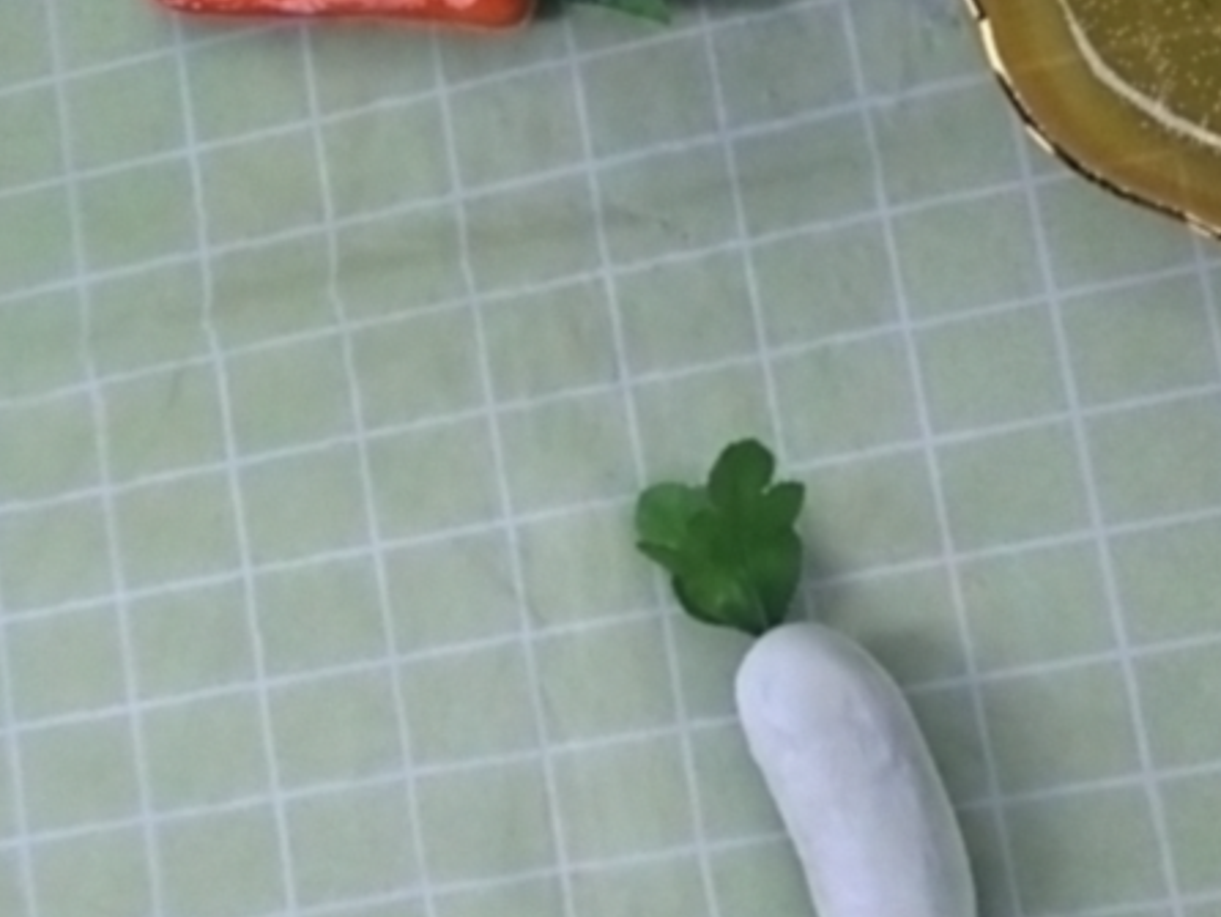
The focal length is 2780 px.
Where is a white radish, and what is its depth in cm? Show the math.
Position in the image: (825, 693)
Edge pixels: (761, 767), (903, 698)
Apparent size = sqrt((903 - 761)^2 + (767 - 698)^2) = 158 px
Physical size: about 4.8 cm
Distance = focal length * physical size / apparent size = 2780 * 4.8 / 158 = 84.5 cm
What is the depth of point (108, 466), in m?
0.987
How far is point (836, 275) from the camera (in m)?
0.925
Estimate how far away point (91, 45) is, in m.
1.021
